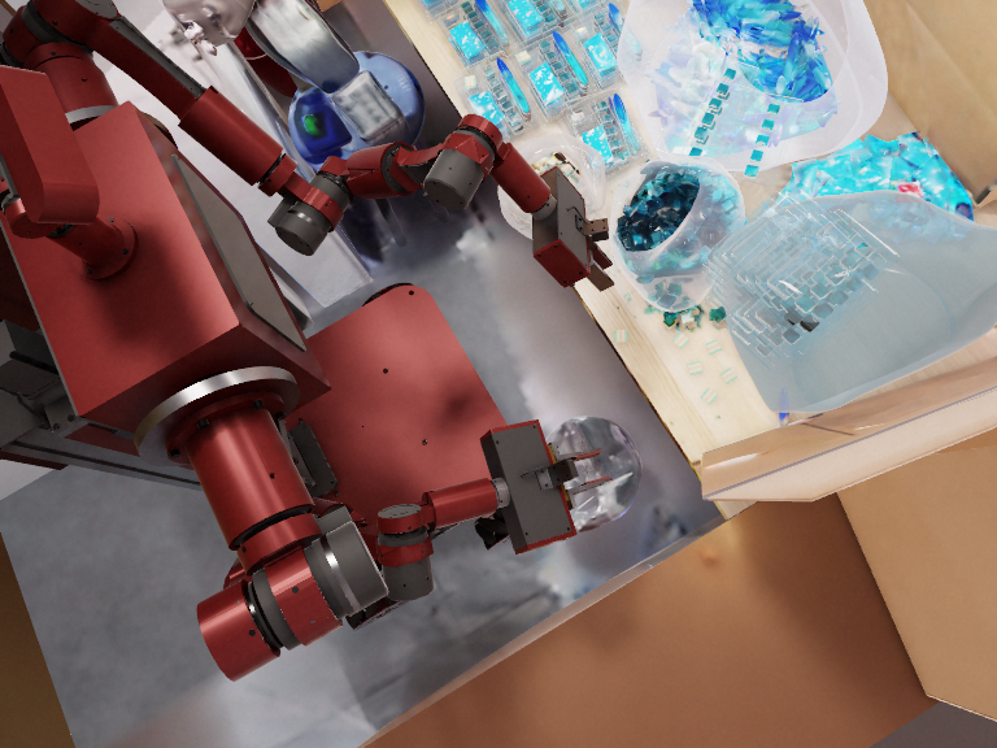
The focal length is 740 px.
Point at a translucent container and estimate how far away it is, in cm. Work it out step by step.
Location: (757, 131)
Edge pixels: (673, 99), (791, 139)
Size in the image = √((791 − 673)² + (139 − 99)²) = 125 px
Actual size ≈ 20.3 cm
Distance = focal length × actual size ÷ size in the image = 740 × 20.3 ÷ 125 = 120.2 cm
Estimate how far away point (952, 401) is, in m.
0.97
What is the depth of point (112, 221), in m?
0.76
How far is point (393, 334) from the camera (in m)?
1.74
